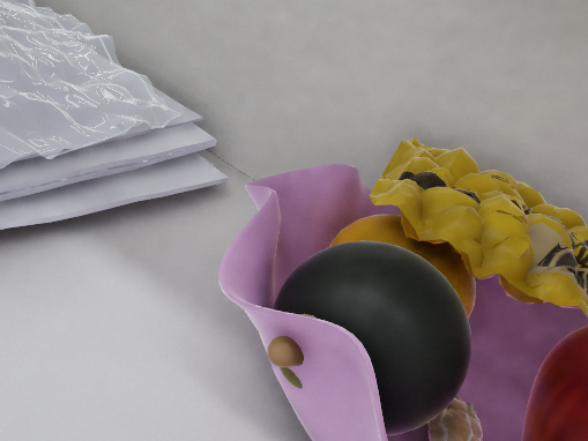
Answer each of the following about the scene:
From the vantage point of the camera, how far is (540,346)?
326mm

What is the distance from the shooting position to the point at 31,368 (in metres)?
0.205

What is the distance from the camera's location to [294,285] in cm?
22.6

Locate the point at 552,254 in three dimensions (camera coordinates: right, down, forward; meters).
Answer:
(0.095, 0.013, 0.268)

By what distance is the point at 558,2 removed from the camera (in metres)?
0.318

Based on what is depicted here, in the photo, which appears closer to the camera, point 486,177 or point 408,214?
point 408,214

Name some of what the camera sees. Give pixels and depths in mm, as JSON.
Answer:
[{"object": "yellow packet", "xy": [538, 240], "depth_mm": 269}]

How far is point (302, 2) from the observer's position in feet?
1.181

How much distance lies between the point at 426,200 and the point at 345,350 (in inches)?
3.93

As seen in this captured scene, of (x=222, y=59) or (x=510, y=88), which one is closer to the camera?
(x=510, y=88)

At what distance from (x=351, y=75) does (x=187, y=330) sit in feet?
0.549

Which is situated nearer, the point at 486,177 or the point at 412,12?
the point at 486,177

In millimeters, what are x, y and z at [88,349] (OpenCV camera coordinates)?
(-64, 40, 222)

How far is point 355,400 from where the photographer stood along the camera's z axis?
0.193m

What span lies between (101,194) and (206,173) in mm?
74

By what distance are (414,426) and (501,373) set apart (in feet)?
0.383

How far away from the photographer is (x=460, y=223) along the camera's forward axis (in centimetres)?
26.0

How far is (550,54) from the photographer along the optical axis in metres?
0.325
